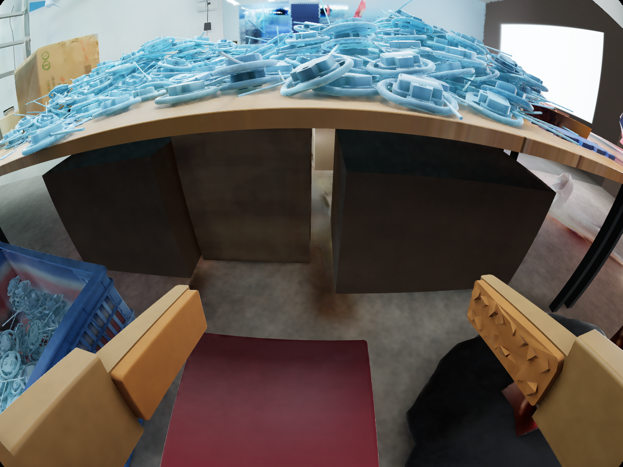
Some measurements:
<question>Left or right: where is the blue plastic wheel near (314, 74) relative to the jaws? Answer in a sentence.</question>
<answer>Horizontally, the blue plastic wheel near (314, 74) is offset from the gripper to the left.</answer>
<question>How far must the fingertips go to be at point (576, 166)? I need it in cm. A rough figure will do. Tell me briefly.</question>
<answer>The distance separating point (576, 166) from the fingertips is 45 centimetres.</answer>
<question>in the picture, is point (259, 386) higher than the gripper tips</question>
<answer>No.</answer>
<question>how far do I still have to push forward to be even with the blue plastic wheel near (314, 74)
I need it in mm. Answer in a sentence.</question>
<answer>The forward offset of the blue plastic wheel near (314, 74) from the gripper's fingertips along the gripper's axis is 266 millimetres.</answer>
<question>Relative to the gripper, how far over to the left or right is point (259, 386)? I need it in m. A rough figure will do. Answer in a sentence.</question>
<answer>The left/right gap between the gripper fingers and point (259, 386) measures 0.09 metres left.</answer>
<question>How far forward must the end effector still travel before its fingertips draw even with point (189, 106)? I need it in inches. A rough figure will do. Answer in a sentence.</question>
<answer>Only counting the approach direction, point (189, 106) is forward of the fingertip plane by 10 inches.</answer>
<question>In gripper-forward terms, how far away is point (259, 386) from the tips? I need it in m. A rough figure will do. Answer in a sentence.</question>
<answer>Along where the gripper points, the separation between its tips and point (259, 386) is 0.20 metres.</answer>
